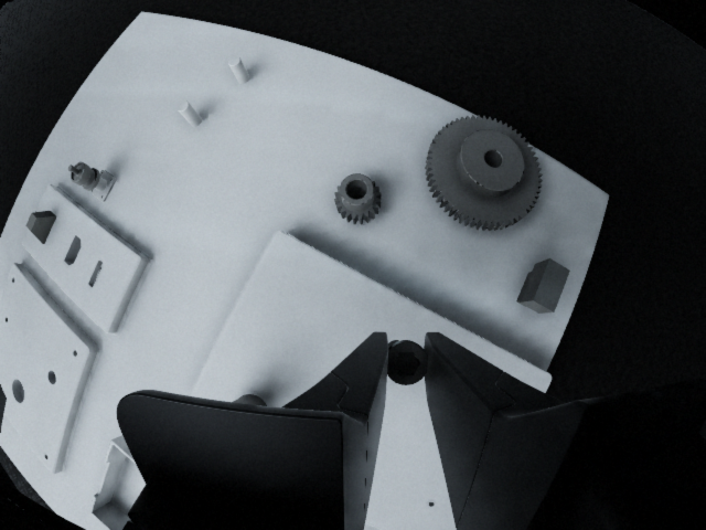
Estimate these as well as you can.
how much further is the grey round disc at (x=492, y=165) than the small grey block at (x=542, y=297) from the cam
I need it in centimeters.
3.0 centimetres
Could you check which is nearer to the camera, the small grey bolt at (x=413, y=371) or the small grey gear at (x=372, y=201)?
the small grey bolt
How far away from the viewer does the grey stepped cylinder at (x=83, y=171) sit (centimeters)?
16.4 centimetres
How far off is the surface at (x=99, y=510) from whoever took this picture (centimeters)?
14.5 centimetres
